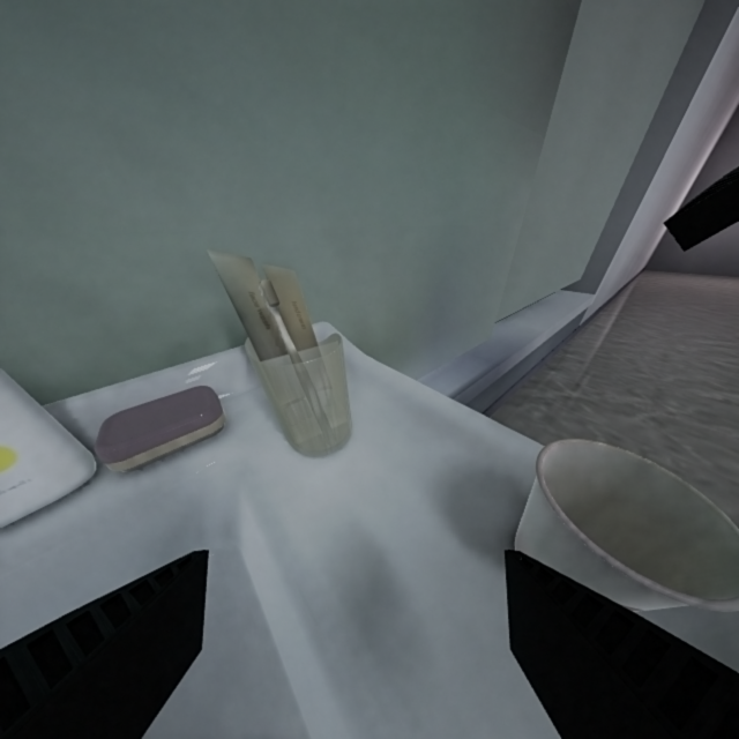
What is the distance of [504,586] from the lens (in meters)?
0.147

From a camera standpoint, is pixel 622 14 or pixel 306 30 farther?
pixel 622 14

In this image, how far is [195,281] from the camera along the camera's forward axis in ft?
1.141

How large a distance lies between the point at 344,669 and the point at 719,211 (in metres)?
0.382

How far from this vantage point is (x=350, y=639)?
0.130 meters

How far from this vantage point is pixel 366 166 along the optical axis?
0.445 meters

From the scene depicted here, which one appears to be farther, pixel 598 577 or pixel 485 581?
pixel 485 581

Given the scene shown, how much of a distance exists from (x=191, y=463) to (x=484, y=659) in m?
0.284

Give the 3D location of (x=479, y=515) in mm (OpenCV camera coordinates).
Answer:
(89, 118, 182)

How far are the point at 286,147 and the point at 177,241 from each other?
8.85 inches

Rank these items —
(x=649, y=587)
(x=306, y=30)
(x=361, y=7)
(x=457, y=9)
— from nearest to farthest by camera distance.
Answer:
(x=649, y=587)
(x=306, y=30)
(x=361, y=7)
(x=457, y=9)

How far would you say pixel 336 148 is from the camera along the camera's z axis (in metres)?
0.400

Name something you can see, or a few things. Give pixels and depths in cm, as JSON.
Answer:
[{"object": "toothbrush", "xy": [296, 358], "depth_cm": 22.9}, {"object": "mauve soap container", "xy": [196, 407], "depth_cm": 24.8}, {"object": "translucent toiletry holder", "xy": [319, 424], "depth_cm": 22.2}, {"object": "rounded rectangular block", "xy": [170, 448], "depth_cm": 22.8}]

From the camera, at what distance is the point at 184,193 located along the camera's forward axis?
1.002 ft

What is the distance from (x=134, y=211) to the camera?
0.934 ft

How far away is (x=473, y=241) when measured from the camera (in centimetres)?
76.9

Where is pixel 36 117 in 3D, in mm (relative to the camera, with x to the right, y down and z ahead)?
(-331, -251, 223)

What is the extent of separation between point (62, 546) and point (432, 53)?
893 mm
